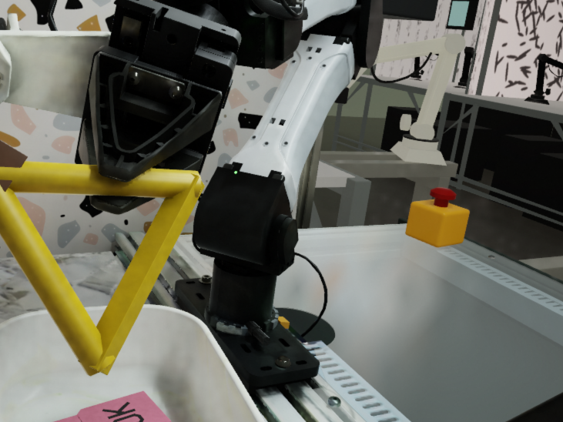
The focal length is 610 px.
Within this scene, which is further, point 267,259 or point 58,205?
point 58,205

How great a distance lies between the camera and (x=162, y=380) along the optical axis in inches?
19.64

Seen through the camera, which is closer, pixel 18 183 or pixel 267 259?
pixel 18 183

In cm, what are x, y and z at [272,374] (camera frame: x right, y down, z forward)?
(-0.8, 13.7, 50.9)

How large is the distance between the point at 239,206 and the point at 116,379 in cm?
17.7

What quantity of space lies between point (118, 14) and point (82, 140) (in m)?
0.066

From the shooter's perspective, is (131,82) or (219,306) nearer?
(131,82)

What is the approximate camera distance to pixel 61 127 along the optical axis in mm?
778

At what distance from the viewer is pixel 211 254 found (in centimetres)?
57.3

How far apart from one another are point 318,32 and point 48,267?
49.6 centimetres

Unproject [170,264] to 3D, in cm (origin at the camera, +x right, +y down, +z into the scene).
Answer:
(-14.1, 6.8, 76.2)

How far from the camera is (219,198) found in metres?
0.535

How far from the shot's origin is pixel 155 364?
1.645ft

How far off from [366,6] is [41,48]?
1.332 ft

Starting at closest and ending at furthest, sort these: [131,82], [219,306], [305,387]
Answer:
[131,82] → [305,387] → [219,306]

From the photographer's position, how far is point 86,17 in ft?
2.495

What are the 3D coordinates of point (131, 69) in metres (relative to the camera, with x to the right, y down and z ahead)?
(-0.071, -0.067, 0.285)

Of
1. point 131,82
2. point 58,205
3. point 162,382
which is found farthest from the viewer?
point 58,205

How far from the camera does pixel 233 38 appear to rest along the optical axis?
29.6 centimetres

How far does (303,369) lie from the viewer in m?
0.525

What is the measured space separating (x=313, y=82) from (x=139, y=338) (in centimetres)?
29.8

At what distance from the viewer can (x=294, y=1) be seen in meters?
0.422
